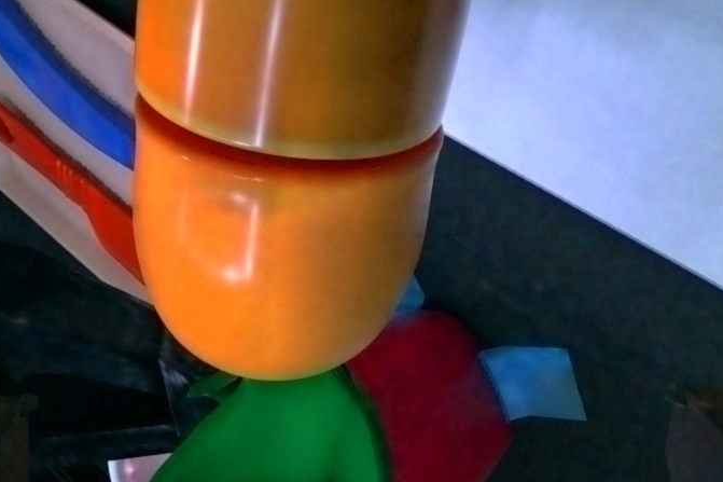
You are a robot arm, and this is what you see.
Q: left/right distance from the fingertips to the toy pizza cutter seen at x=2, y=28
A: 14.2 centimeters to the left
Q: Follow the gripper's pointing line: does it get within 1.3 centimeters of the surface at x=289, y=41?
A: Nope
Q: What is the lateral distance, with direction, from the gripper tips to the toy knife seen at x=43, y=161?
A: 13.3 centimeters to the left
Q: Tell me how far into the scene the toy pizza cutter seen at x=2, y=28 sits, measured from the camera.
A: 44.7 centimeters
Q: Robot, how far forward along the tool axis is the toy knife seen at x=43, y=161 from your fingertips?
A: 34.4 centimeters
